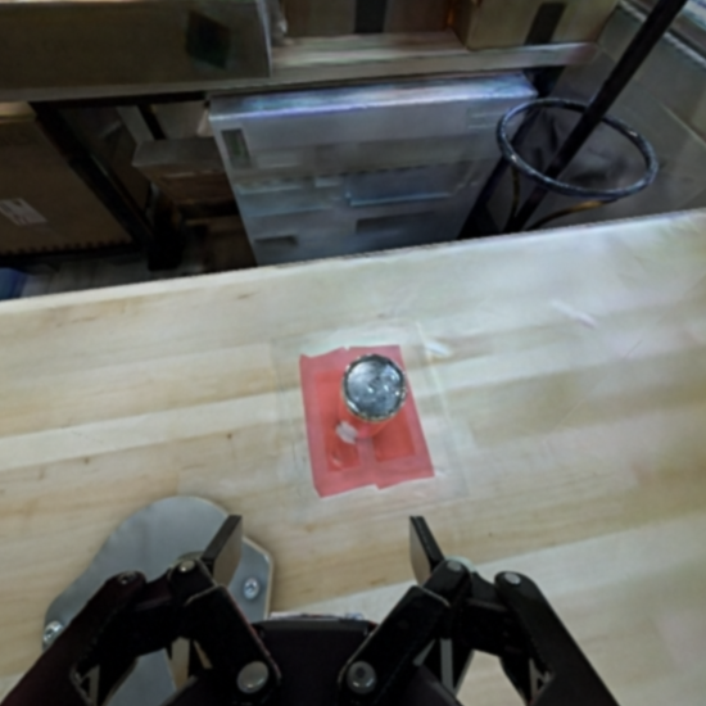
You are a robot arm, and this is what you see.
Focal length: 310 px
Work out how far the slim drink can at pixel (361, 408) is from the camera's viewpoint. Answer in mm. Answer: Around 250mm.
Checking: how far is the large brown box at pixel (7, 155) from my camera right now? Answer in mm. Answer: Around 738mm.
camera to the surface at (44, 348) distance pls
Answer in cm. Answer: Around 38.1cm.
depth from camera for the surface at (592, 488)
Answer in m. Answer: Around 0.377m.
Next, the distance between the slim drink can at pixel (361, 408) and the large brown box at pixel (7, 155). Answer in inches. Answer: Around 48.3in.
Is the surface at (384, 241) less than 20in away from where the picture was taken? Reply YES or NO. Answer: NO.
